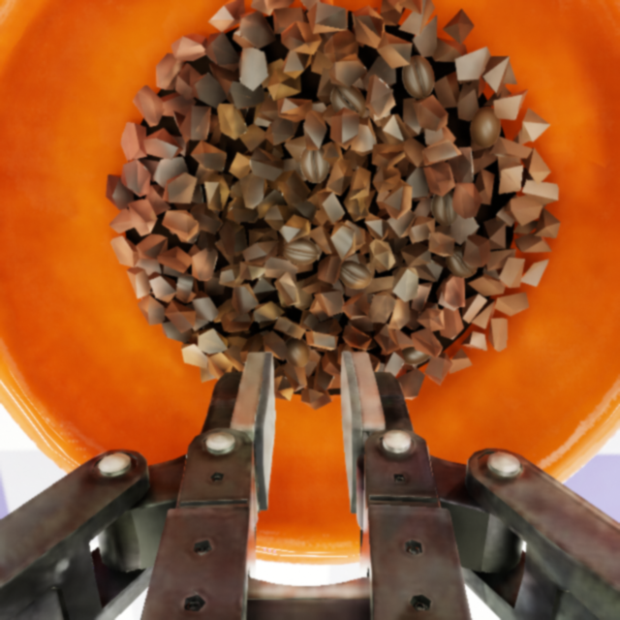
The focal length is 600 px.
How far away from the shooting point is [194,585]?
0.08m

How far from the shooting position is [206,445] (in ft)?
0.36

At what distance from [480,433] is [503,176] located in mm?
70

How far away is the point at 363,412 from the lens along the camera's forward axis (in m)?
0.12

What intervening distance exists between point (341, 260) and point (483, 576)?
8.4 centimetres

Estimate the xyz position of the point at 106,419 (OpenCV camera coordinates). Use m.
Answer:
(-0.054, 0.029, 0.156)

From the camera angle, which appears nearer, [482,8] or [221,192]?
[482,8]

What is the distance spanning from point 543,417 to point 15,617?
0.13 meters

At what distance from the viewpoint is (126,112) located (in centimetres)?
15.4

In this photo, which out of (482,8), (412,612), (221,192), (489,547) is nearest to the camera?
(412,612)

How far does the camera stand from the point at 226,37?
144 mm

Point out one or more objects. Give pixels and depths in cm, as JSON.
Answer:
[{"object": "coffee bean", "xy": [294, 345], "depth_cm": 17.4}]

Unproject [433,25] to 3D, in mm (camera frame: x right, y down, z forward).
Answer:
(30, -69, 144)

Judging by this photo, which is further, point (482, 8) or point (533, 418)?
point (533, 418)

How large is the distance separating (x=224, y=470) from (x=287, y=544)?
0.06 m

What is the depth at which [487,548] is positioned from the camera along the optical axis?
10.6 cm

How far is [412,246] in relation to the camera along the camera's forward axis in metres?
0.16

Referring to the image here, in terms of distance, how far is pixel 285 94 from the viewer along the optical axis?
147 millimetres
